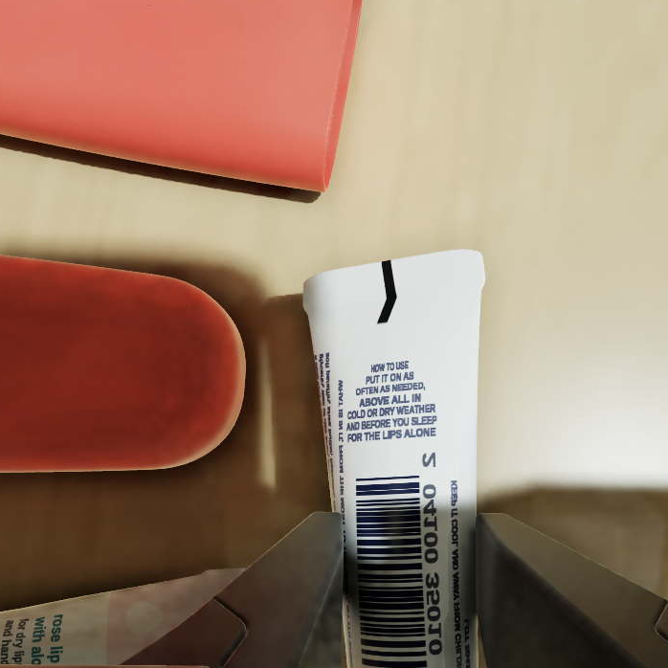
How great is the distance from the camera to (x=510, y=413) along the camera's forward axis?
14.5cm

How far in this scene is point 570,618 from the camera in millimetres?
71

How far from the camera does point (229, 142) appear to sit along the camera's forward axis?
136 mm

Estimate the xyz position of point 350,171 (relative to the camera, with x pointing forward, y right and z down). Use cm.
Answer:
(15.3, 0.3, -3.1)

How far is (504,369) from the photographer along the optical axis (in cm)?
14.6

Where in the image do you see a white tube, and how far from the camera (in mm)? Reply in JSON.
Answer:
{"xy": [393, 503], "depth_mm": 102}

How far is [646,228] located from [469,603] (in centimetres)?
8.5

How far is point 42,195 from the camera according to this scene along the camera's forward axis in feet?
0.510

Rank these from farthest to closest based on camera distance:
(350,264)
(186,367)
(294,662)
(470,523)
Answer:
(350,264), (186,367), (470,523), (294,662)

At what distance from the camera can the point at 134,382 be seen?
128 millimetres

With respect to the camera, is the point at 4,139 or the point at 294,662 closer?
the point at 294,662

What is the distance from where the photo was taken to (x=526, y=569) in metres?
0.083

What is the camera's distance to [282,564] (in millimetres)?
83

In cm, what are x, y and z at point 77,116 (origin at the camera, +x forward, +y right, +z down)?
(13.8, -4.5, -3.8)

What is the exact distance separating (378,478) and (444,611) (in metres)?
0.019

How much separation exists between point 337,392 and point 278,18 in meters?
0.067

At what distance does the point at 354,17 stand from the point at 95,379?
0.279 feet
